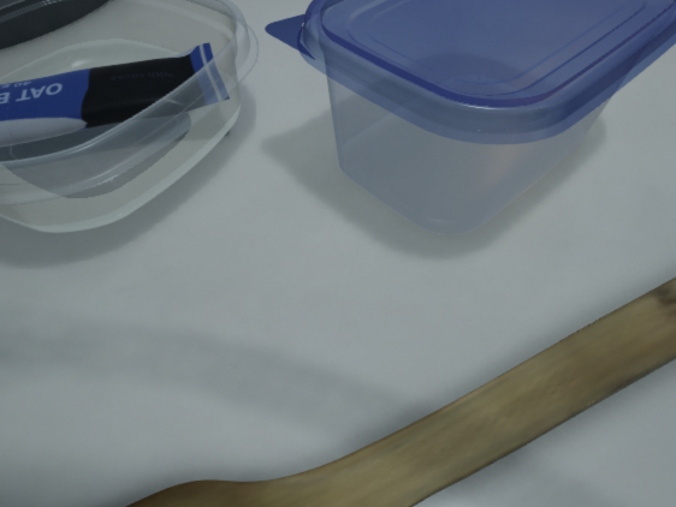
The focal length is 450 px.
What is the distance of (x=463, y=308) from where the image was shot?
0.182 metres

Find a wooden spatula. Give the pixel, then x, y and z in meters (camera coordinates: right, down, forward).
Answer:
(531,410), at (0.062, 0.051, 0.148)

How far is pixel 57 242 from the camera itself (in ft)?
0.658

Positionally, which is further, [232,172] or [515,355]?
[232,172]

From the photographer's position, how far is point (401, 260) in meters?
0.197

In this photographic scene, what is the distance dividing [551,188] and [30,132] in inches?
10.11

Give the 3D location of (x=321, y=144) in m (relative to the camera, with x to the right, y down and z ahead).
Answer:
(-0.009, -0.059, 0.246)

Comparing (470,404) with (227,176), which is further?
(227,176)

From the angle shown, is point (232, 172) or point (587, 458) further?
point (232, 172)

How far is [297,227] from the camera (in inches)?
8.19

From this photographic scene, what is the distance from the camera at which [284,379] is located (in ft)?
0.532

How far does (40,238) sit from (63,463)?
4.18 inches

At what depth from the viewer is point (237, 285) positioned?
0.187 metres

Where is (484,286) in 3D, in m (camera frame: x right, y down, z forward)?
(0.060, 0.014, 0.189)

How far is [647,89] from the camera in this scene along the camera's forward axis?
0.923 feet

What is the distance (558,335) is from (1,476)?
198 mm

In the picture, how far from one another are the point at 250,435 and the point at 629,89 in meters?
0.291

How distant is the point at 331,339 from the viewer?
0.172m
